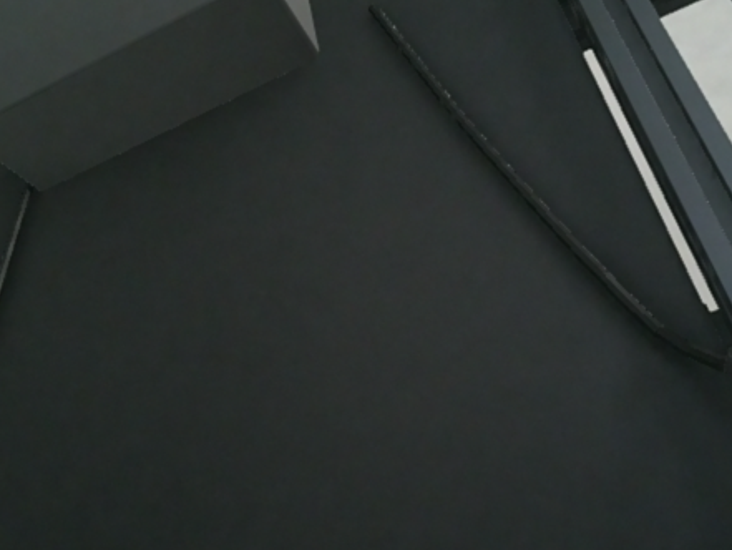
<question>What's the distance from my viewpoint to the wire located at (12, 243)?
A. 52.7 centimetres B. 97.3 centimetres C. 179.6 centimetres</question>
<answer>A</answer>
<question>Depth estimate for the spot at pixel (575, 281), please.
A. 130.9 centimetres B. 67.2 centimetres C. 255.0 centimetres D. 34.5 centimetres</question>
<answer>D</answer>
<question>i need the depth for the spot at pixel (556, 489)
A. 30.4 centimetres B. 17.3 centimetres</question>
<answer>A</answer>
